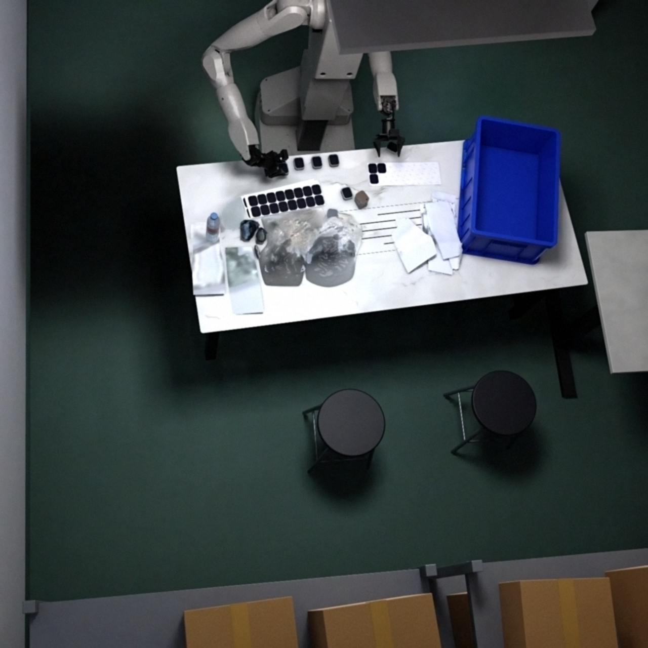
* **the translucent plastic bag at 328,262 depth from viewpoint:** 4.1 metres
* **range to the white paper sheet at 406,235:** 4.2 metres
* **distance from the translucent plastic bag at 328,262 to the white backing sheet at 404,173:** 0.6 metres
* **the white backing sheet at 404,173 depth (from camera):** 4.4 metres
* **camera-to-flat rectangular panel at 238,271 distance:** 4.1 metres
